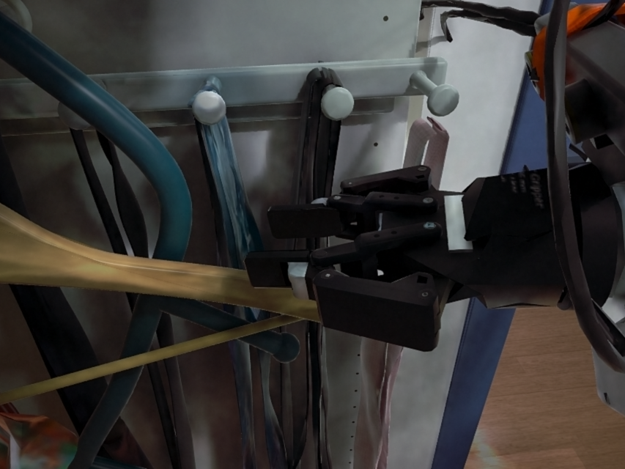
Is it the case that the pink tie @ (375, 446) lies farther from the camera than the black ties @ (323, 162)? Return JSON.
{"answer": true}
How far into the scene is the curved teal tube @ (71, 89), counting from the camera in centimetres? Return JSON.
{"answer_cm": 22.3}
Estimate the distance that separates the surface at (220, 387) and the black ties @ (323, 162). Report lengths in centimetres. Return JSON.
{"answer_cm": 30.9}
